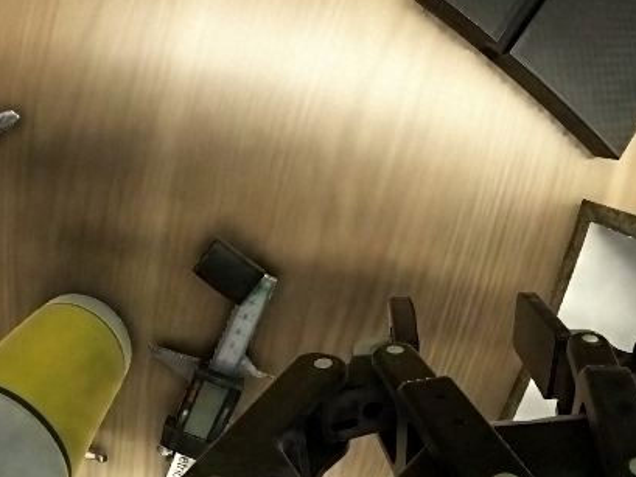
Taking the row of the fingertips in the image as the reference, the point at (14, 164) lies above it.
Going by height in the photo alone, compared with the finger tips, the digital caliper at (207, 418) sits lower.
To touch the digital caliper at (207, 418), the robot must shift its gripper 12.6 cm to the left, 10.4 cm down and 7.3 cm forward.
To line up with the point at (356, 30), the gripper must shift left.
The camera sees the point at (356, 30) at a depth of 23.5 cm.
